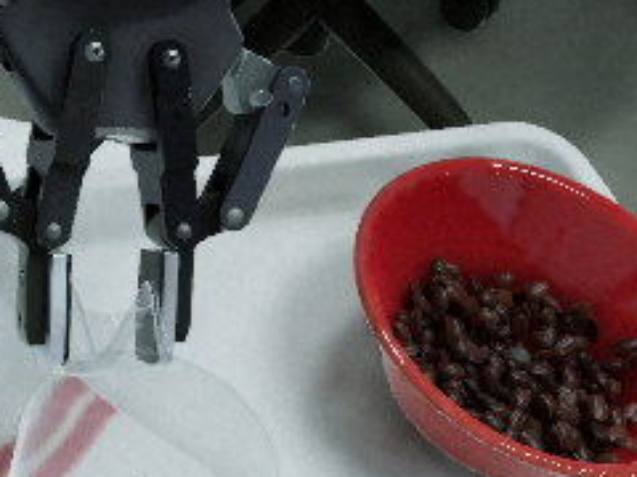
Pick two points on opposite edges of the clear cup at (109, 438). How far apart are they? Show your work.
Physical span: about 7.9 cm
Endpoints: (16, 438), (272, 438)
Apparent span = 272 - 16 = 256 px
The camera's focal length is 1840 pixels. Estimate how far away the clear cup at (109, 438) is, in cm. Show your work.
Distance from the camera = focal length * physical span / apparent span = 1840 * 7.9 / 256 = 56.8 cm
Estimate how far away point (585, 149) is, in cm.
212.2
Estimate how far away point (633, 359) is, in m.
0.761
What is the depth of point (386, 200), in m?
0.739
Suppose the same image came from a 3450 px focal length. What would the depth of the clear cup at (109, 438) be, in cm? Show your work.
Distance from the camera = focal length * physical span / apparent span = 3450 * 7.9 / 256 = 106.5 cm
